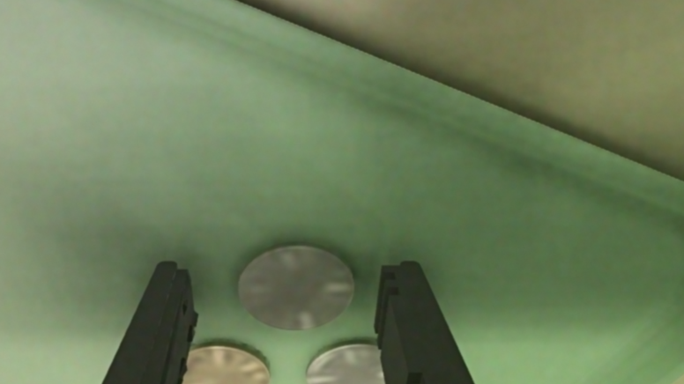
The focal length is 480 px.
The left/right displacement of the spot at [657, 99] relative to the tool tip is 6.3 centimetres to the right.
The gripper is lined up with the spot at [539, 72] once it moves 4.2 centimetres to the right and 4.2 centimetres up.
Viewed through the wrist-mounted camera, the spot at [657, 99] is displaced vertically from the gripper's boresight by 3.7 centimetres up.
The camera's distance to the spot at [657, 99] comes out to 8.3 centimetres.
